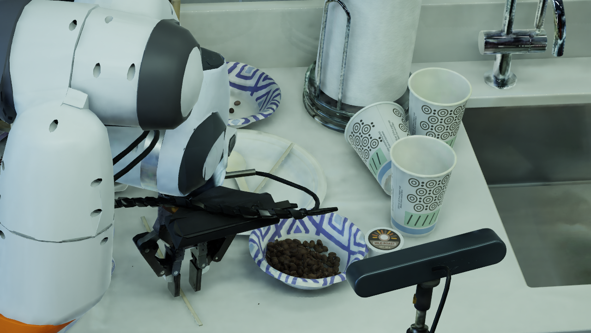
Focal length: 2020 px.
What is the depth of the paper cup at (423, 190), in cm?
270.0
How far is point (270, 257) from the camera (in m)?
2.60
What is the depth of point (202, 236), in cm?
235.9
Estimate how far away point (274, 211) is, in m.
2.37
